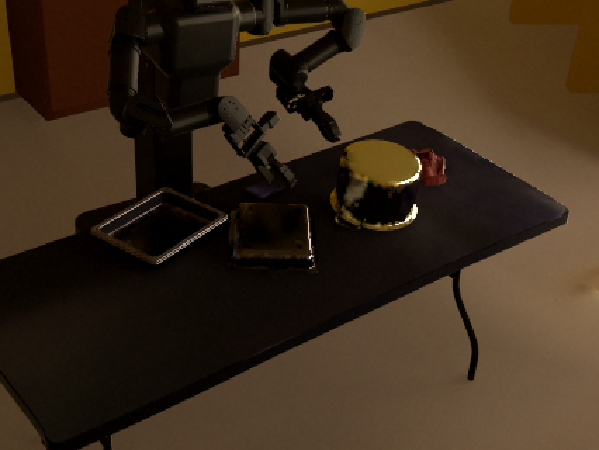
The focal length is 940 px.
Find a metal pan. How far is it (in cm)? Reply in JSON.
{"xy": [170, 232], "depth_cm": 281.0}
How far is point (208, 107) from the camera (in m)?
2.720
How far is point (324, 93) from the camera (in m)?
3.138
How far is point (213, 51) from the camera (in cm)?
291.6
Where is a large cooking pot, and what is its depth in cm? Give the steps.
Pixel: (391, 196)
Edges: (371, 230), (380, 140)
Span in pixels = sqrt((380 - 371)^2 + (230 - 140)^2) = 90 px
Actual span: about 29.4 cm
Distance from the camera = focal length * actual span / span in pixels = 940 * 29.4 / 90 = 307.1 cm
